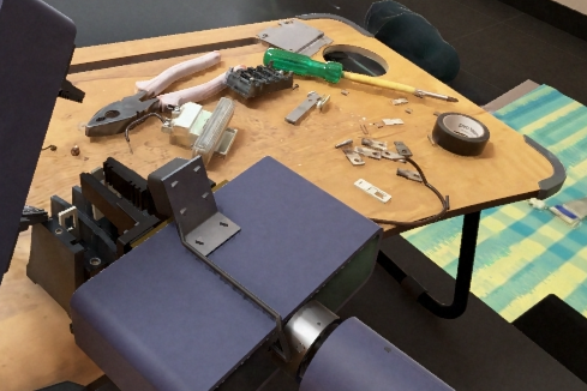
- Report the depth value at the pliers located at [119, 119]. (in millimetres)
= 621
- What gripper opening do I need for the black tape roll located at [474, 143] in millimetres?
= 53
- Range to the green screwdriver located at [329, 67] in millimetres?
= 766
